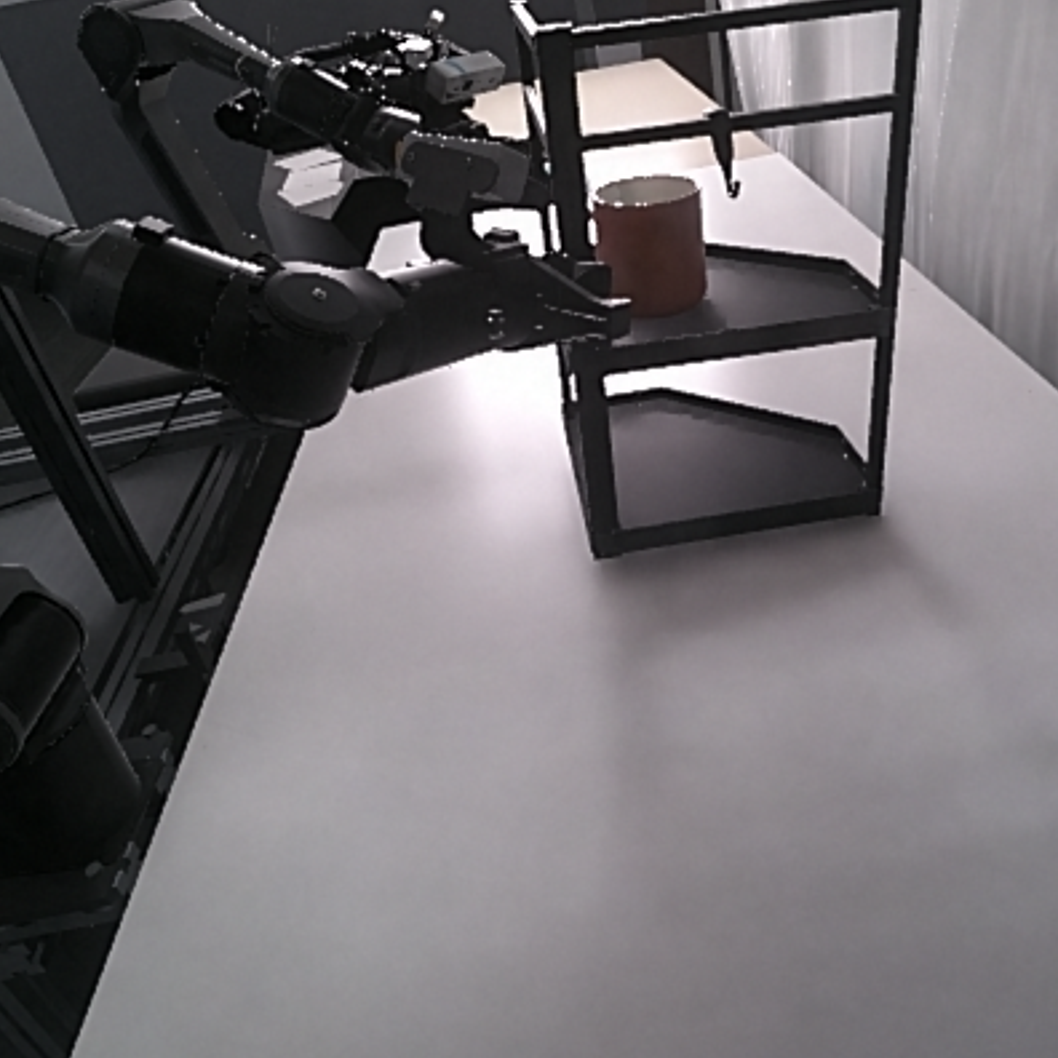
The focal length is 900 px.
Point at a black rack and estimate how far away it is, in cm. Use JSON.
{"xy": [666, 492], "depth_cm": 75.3}
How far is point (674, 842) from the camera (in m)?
0.51
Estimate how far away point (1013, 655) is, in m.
0.58
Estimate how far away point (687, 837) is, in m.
0.51
